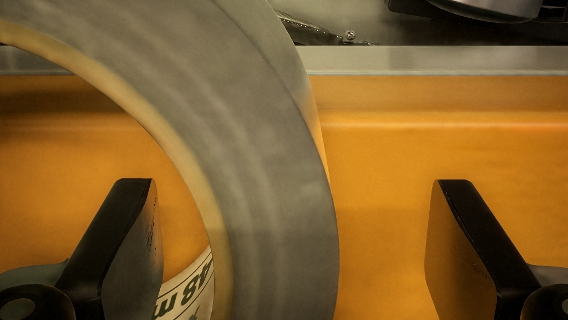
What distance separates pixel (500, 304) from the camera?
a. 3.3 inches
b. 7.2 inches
a.
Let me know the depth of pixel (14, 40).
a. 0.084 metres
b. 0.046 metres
a.
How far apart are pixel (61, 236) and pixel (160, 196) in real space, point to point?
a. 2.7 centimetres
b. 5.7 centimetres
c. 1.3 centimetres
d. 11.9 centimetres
a.
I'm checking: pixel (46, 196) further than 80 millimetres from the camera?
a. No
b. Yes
b.
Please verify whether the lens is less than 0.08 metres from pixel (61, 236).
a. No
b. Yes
a.
